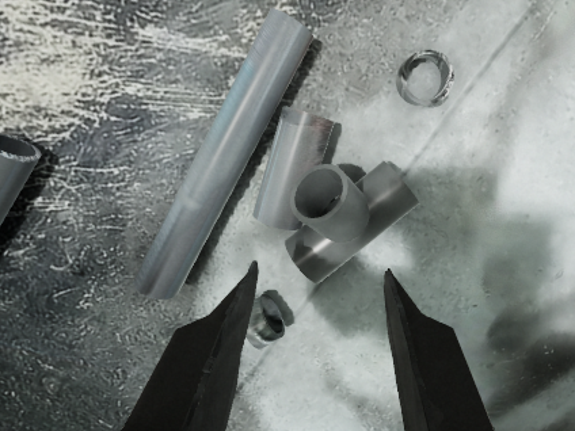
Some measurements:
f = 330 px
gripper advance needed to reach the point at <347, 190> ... 1 inch
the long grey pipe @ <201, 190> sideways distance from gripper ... left: 2 inches
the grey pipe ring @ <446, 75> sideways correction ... right: 2 inches
